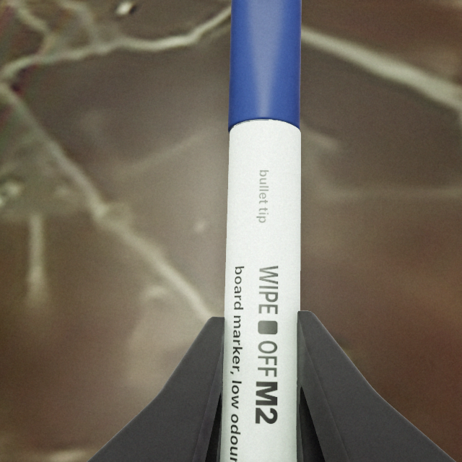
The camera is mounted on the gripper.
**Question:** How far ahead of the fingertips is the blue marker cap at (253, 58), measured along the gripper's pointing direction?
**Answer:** 3.3 centimeters.

